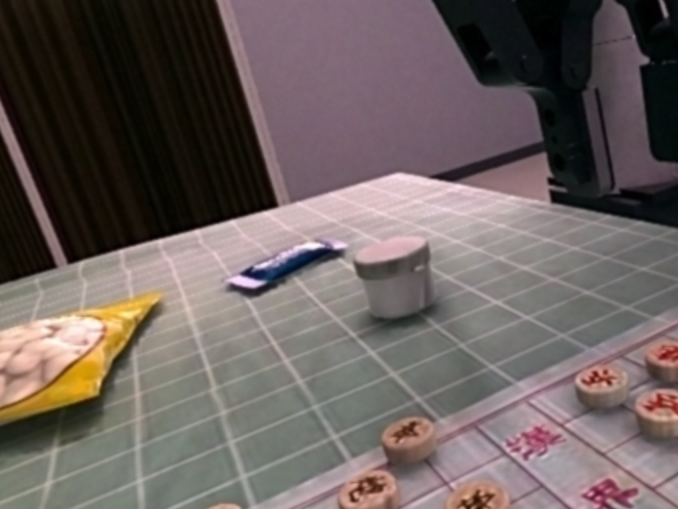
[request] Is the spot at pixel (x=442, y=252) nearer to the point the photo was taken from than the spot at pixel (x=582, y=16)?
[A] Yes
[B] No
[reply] B
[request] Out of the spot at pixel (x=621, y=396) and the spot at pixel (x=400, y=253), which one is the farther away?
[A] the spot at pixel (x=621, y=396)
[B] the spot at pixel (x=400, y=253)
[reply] B
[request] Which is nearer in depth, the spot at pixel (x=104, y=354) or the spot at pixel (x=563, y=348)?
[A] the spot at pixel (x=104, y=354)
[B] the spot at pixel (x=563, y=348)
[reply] B
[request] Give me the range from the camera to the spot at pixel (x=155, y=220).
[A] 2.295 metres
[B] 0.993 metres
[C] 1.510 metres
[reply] C
